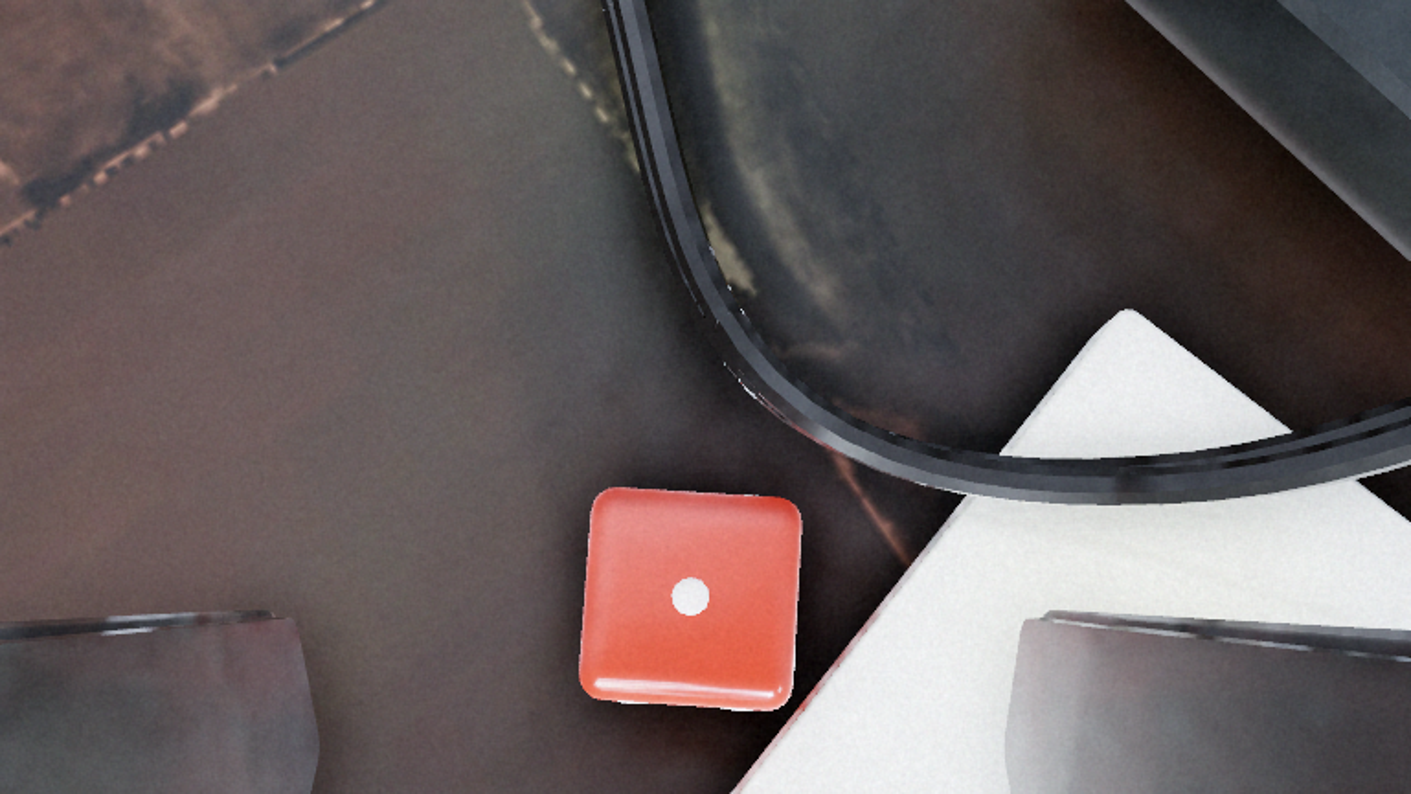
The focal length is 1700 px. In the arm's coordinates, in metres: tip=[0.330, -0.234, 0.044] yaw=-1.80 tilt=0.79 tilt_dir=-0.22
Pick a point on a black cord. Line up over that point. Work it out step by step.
Black cord: at (662, 158)
Where the gripper would land: (667, 675)
Error right in the picture ≈ -0.001 m
Error up in the picture ≈ 0.040 m
Picture right, in the arm's axes = (cos(yaw), sin(yaw)) = (cos(-1.80), sin(-1.80)) = (-0.227, -0.974)
Picture up, in the arm's axes = (-sin(yaw), cos(yaw)) = (0.974, -0.227)
Move = error right · picture right + error up · picture up = -0.001 · (-0.227, -0.974) + 0.040 · (0.974, -0.227) = (0.039, -0.008) m
New position = tip + move = (0.330, -0.234) + (0.039, -0.008) = (0.369, -0.242) m
Length of the move = √(0.039² + (-0.008)²) = 0.040 m
Lined up to begin with (within 0.02 m)? 0.040 ≥ 0.02, so no
